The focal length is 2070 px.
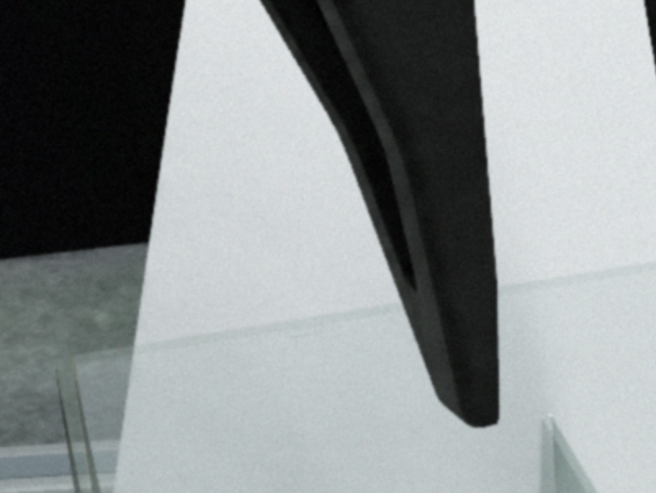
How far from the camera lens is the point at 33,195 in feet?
5.568

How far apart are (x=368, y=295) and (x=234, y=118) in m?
0.077

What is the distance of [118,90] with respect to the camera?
1667mm

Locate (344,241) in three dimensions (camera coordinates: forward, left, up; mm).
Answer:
(365, -3, 1)

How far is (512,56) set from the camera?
437 millimetres

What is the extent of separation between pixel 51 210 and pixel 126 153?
3.15 inches

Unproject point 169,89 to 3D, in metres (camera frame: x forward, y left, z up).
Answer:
(1.672, 0.128, 0.127)

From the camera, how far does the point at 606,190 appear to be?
1.240ft

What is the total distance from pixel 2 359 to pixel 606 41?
1.185 meters

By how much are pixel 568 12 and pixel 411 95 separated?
268 mm

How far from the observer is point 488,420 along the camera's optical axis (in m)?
0.216

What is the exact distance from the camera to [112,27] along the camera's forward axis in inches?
64.66

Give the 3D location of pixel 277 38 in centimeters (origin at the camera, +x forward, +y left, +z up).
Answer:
(45.0, 1.1, 4.5)

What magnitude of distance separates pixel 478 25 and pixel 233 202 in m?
0.099

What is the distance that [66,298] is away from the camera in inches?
65.28

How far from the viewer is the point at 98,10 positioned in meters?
1.634

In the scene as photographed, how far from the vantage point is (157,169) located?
5.583ft
